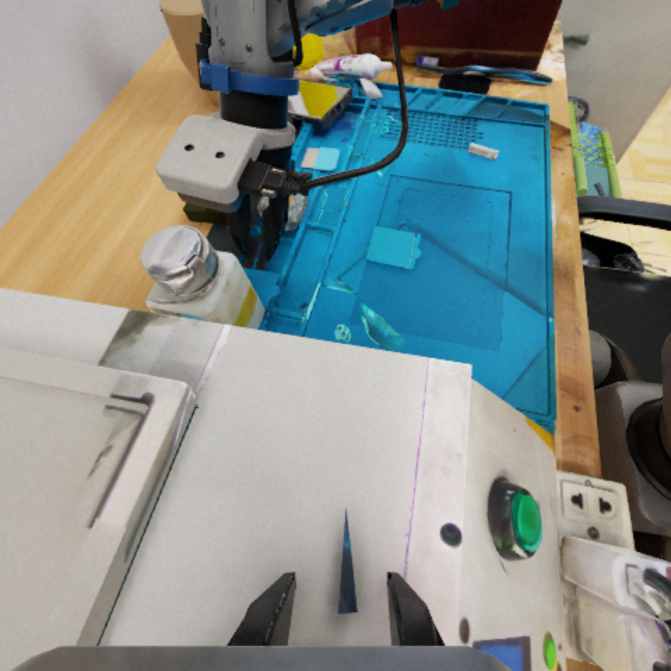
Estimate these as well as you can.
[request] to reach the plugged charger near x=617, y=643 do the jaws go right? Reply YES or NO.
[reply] YES
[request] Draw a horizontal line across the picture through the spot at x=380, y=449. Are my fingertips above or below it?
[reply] In the picture, the fingertips are below the spot at x=380, y=449.
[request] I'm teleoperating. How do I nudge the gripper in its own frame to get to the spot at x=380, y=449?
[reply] In the end effector's own frame, reaching the spot at x=380, y=449 takes a move of 1.5 cm right, 1.8 cm up and 4.7 cm forward.
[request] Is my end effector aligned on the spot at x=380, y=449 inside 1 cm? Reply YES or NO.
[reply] NO
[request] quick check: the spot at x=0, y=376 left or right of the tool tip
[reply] The spot at x=0, y=376? left.
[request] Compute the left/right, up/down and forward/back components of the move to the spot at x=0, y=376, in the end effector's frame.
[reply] Go 14.6 cm left, 5.1 cm up and 4.9 cm forward.
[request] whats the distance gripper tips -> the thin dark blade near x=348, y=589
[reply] 2.0 cm away.
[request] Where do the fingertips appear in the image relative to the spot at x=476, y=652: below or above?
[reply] In the image, the fingertips are above the spot at x=476, y=652.
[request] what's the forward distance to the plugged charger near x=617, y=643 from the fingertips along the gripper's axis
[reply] About 3.9 cm.
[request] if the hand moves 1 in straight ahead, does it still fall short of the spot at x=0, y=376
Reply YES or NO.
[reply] YES
